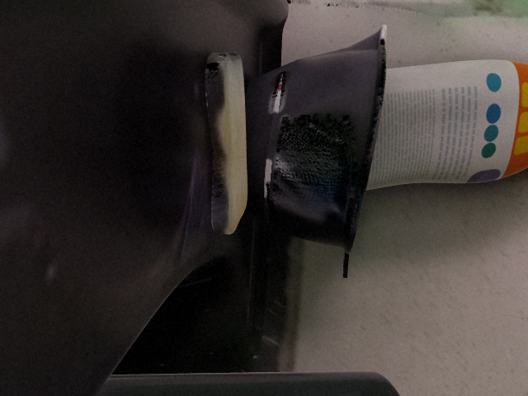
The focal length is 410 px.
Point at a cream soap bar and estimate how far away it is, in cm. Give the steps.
Pixel: (223, 186)
Edge pixels: (223, 52), (231, 233)
Apparent span = sqrt((231 - 223)^2 + (233 - 52)^2) = 181 px
Real span: about 8.4 cm
Distance from the camera = focal length * real span / apparent span = 410 * 8.4 / 181 = 19.0 cm
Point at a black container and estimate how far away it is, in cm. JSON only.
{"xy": [318, 199], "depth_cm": 24.1}
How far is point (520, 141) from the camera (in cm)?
29.6
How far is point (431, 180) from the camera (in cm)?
31.4
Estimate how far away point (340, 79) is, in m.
0.234
